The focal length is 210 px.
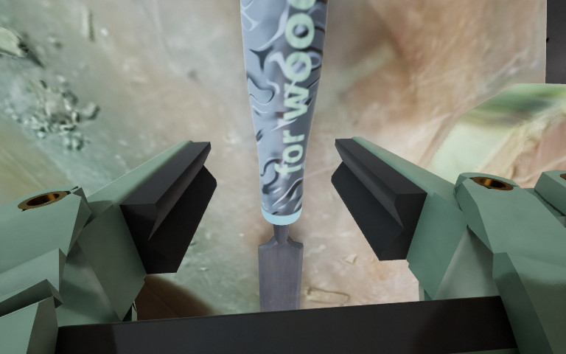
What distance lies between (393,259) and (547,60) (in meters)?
0.849

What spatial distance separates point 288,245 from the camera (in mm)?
146

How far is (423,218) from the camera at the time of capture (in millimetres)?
51

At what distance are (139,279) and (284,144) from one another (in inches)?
2.76

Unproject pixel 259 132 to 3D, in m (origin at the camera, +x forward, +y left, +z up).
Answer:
(0.098, 0.011, 0.021)

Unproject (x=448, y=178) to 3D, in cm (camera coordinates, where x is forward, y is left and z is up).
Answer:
(12.6, -9.9, -0.1)

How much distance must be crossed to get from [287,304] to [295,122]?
0.167m

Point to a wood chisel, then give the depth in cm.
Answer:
(293,74), 8.0 cm

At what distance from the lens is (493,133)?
0.110 meters

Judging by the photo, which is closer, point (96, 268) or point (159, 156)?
point (96, 268)

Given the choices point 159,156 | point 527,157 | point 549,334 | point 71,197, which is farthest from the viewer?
point 527,157

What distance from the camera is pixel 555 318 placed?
1.8 centimetres

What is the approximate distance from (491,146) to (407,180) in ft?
0.305

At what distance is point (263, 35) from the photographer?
2.93 inches

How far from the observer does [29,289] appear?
0.021 metres

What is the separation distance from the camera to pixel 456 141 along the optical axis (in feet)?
0.418

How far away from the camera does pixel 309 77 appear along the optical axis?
0.273 feet

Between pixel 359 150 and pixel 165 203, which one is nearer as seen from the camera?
pixel 165 203
